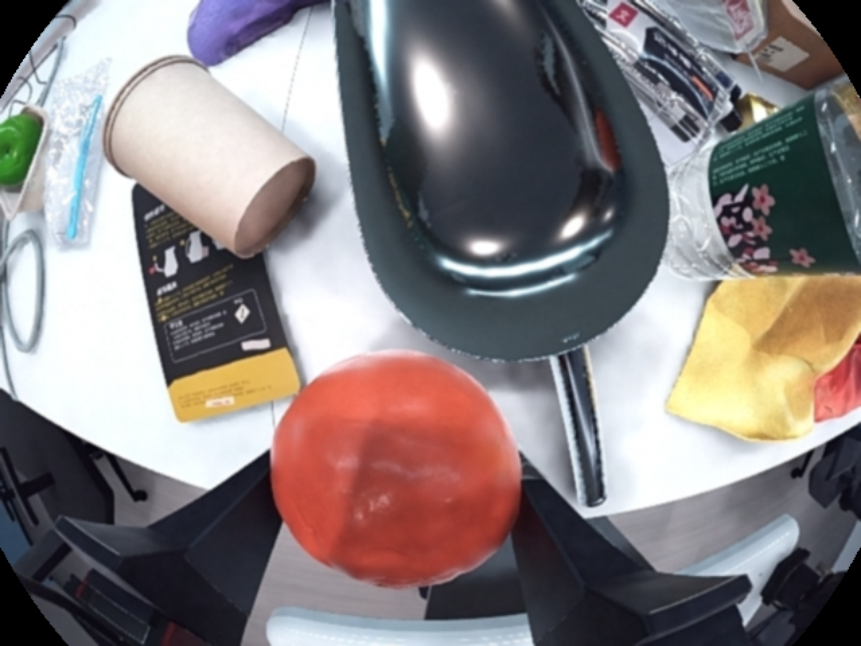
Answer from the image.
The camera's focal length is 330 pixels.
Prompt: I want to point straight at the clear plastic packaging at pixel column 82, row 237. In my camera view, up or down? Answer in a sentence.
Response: To face the clear plastic packaging at pixel column 82, row 237 head-on, the arm should shift in its camera frame up.

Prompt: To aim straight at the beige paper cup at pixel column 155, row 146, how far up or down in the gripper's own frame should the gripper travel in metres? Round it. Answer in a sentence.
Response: In end-effector coordinates, the vertical delta from the gripper's pointing axis to the beige paper cup at pixel column 155, row 146 is 0.11 meters up.

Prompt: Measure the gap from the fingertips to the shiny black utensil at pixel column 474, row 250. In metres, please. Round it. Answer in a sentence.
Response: Measured from the fingertips, the shiny black utensil at pixel column 474, row 250 is 0.09 meters away.

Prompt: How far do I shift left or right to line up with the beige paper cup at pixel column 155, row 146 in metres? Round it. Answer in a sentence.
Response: The side offset from the fingertips to the beige paper cup at pixel column 155, row 146 works out to 0.10 meters to the left.

